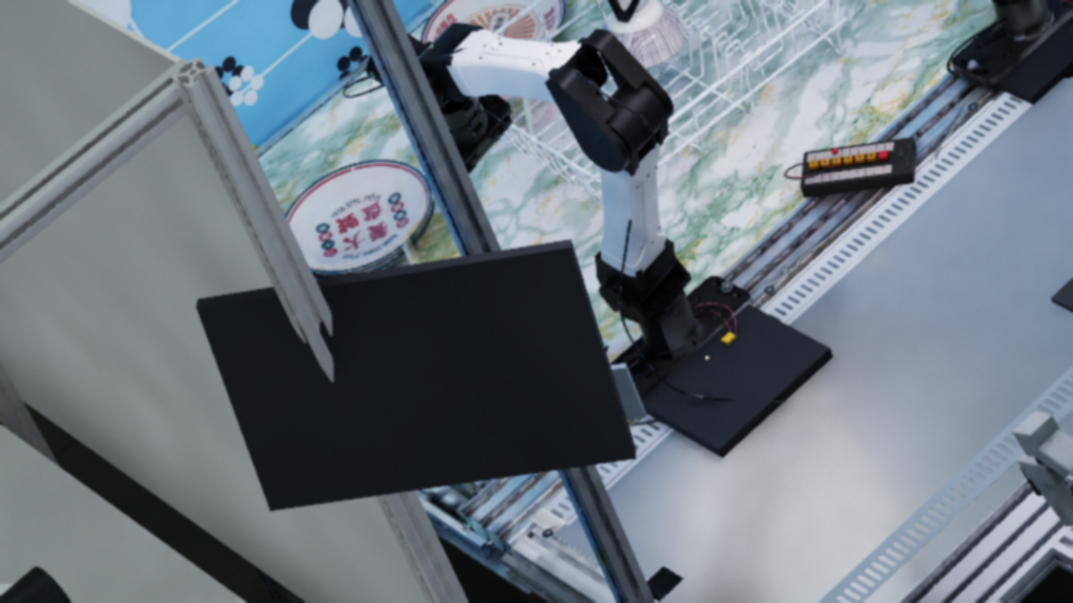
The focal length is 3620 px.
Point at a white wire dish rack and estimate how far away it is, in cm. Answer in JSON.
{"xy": [736, 103], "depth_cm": 433.0}
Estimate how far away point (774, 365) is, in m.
4.067
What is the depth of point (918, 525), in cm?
385.2
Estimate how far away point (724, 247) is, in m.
4.255
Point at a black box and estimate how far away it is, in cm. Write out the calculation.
Location: (852, 170)
Edge pixels: (785, 177), (916, 159)
Apparent size = sqrt((916 - 785)^2 + (177 - 159)^2) = 132 px
Actual size: about 15.6 cm
Depth = focal length * actual size / apparent size = 3620 * 15.6 / 132 = 427.8 cm
